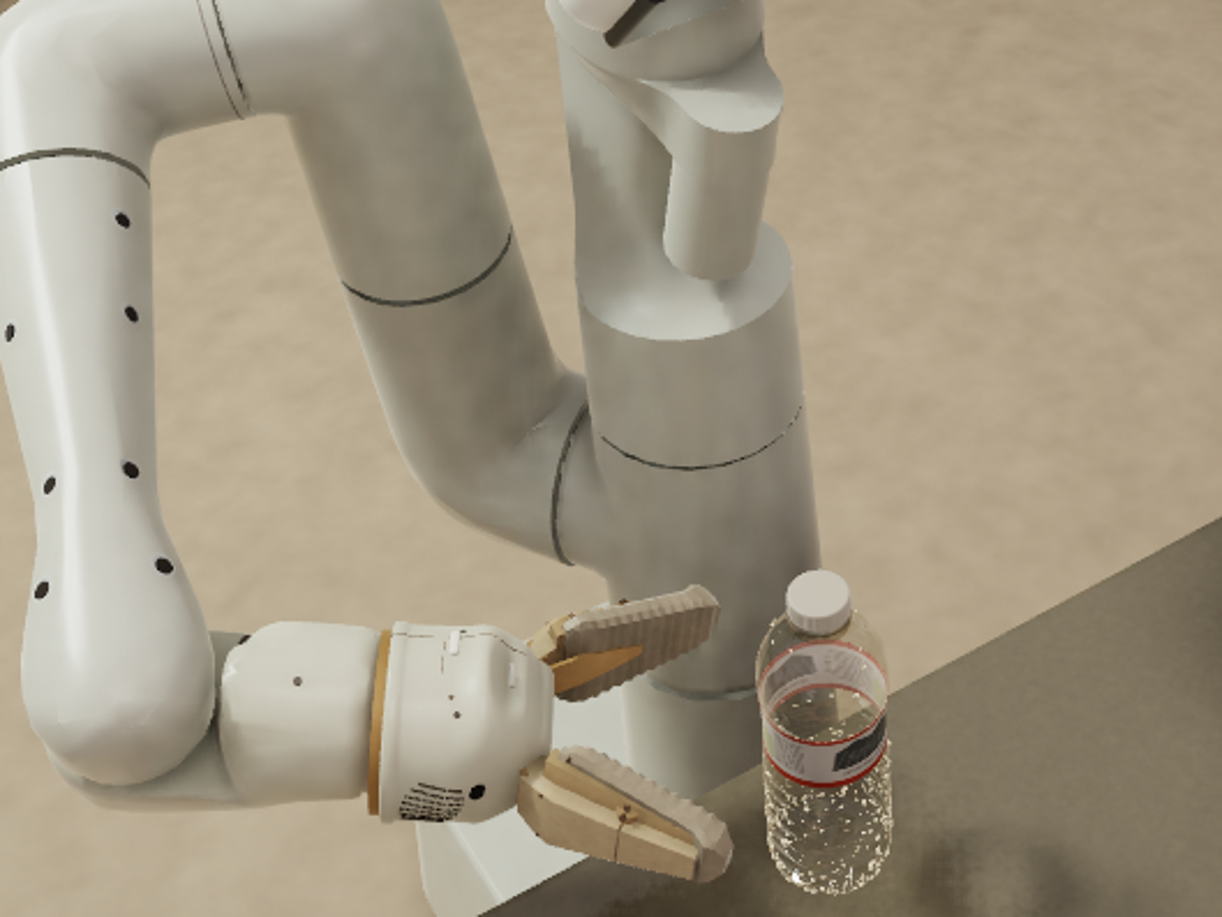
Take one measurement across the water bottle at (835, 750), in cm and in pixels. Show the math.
True span ≈ 6.1 cm
Opposite edges: (762, 752), (888, 750)
Span in pixels = √((888 − 762)² + (752 − 750)²) = 126 px
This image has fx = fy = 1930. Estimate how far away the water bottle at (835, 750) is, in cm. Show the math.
Distance = focal length × true span ÷ span in pixels = 1930 × 6.1 ÷ 126 = 93.4 cm
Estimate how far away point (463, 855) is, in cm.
169.6
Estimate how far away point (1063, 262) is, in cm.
273.3
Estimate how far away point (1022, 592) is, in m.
2.255
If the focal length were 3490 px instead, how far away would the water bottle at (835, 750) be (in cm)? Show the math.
Distance = focal length × true span ÷ span in pixels = 3490 × 6.1 ÷ 126 = 169.0 cm
